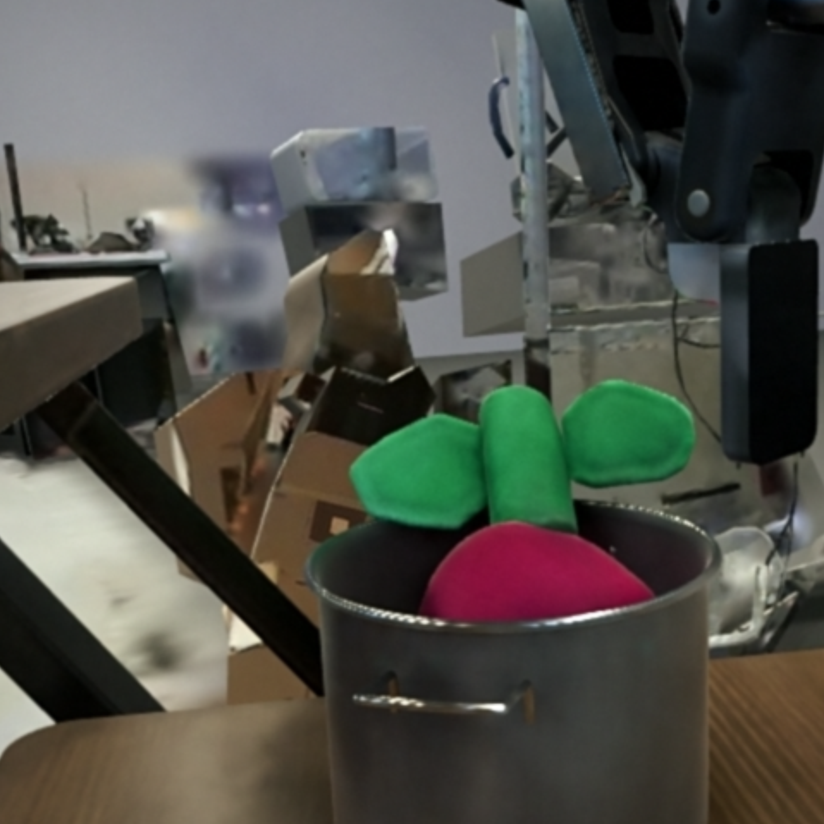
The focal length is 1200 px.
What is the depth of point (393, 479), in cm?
30.7
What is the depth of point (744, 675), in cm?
36.8
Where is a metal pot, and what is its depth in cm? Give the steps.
Pixel: (461, 774)
Edge pixels: (328, 735), (708, 690)
Span in pixels = √((708 - 328)² + (735 - 690)²) = 383 px
Physical span ≈ 8.3 cm
Distance from the camera = focal length × physical span / span in pixels = 1200 × 8.3 / 383 = 26.0 cm
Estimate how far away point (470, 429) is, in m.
0.315
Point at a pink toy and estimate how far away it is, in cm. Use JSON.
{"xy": [516, 429], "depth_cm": 30.5}
